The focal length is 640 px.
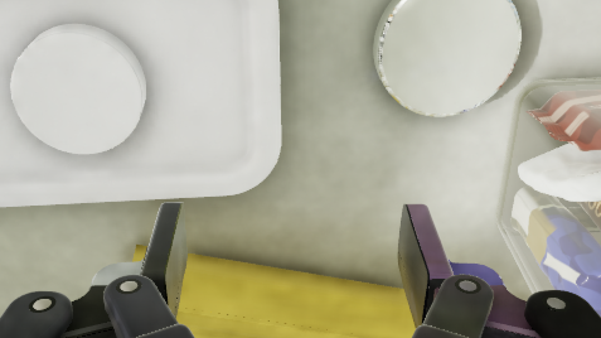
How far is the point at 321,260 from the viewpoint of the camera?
1.142 ft

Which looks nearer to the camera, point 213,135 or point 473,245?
point 213,135

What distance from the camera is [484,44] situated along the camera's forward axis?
0.290m

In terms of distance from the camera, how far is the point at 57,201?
0.281 metres

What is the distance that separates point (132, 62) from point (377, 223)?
0.155 metres

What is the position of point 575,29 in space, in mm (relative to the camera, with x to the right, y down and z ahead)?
(126, -64, 303)

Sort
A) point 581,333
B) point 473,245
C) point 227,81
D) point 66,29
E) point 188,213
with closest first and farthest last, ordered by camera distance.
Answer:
point 581,333 < point 66,29 < point 227,81 < point 188,213 < point 473,245

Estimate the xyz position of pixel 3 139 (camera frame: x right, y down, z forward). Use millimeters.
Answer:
(-126, -13, 269)

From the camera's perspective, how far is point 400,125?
12.46 inches

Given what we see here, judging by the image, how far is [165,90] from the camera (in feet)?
0.874

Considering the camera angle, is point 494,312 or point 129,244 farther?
point 129,244

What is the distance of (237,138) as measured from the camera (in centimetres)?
27.9

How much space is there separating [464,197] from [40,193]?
0.208 m

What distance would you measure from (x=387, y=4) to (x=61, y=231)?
7.68 inches

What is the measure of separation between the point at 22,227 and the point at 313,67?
0.167m

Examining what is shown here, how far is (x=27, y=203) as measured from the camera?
11.02 inches

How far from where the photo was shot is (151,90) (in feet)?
0.872
